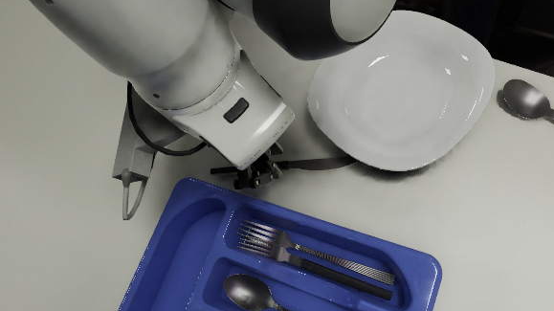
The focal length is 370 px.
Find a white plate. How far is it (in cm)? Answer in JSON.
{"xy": [435, 77], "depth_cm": 48.3}
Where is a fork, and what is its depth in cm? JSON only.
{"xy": [282, 253], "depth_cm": 46.1}
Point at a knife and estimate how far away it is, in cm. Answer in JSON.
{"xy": [326, 162], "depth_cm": 48.8}
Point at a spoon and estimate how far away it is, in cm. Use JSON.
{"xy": [250, 299], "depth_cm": 45.8}
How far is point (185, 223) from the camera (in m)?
0.498
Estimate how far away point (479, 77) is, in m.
0.437
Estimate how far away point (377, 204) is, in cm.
45.8
